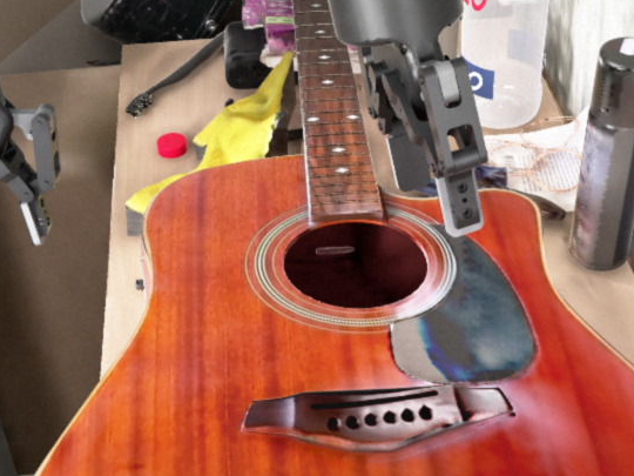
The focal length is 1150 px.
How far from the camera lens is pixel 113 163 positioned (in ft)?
5.203

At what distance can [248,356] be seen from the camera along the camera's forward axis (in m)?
0.733

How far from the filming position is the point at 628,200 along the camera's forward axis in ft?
3.043

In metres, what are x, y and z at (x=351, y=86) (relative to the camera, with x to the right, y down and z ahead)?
(0.030, -0.132, 1.005)

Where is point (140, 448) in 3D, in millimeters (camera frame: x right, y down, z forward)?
(-102, 121, 669)

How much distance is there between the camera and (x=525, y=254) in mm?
817

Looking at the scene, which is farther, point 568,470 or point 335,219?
point 335,219

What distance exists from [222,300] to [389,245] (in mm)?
179

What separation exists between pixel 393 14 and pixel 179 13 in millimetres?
1273

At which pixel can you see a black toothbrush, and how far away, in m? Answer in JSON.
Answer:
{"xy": [182, 73], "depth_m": 1.222}

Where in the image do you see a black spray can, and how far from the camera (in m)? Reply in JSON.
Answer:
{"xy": [619, 161], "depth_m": 0.899}

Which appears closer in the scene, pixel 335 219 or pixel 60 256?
pixel 335 219

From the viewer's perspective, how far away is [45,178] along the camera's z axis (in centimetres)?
84.9

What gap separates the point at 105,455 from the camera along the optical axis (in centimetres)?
66.6

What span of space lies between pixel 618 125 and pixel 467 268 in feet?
0.600

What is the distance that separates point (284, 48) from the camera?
116.6cm

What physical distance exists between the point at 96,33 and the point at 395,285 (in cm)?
129.7

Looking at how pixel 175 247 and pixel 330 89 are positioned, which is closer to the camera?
pixel 175 247

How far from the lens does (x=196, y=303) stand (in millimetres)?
776
